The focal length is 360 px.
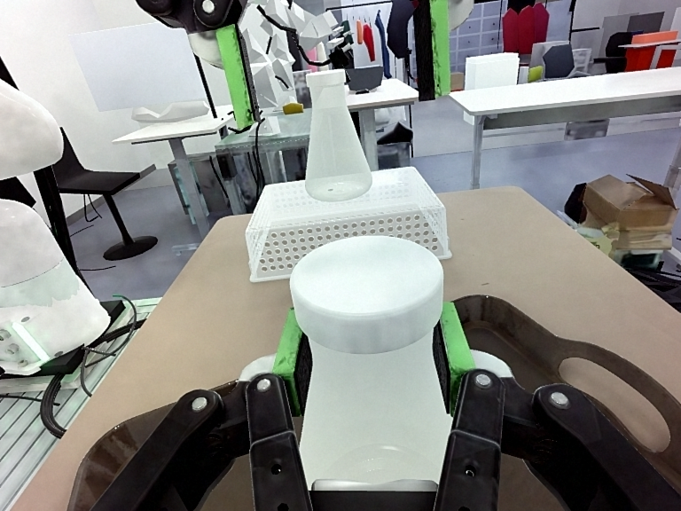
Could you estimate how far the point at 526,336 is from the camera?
0.341m

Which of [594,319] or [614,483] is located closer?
[614,483]

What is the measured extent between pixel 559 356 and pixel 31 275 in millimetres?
700

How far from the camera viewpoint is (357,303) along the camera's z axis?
0.352ft

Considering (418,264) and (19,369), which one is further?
(19,369)

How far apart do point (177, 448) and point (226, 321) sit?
0.360 meters

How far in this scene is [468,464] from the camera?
80 millimetres

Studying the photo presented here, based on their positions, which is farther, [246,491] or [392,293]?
[246,491]

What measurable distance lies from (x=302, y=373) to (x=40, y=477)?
12.35 inches

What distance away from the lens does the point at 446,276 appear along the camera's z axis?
46.9cm

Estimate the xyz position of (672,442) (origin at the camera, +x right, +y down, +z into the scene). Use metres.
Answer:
(0.220, 0.124, 0.240)

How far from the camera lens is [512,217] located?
1.930 feet

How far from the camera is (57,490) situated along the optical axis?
0.925 ft

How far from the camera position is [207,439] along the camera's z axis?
0.106 m

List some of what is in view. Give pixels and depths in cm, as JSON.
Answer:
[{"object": "white plastic basket", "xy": [295, 208], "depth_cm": 53.1}, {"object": "translucent conical flask", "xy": [331, 180], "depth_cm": 50.7}]

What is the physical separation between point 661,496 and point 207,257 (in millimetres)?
593

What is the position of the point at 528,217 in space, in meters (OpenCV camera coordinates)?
(0.303, -0.061, 0.582)

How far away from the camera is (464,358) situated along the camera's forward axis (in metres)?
0.116
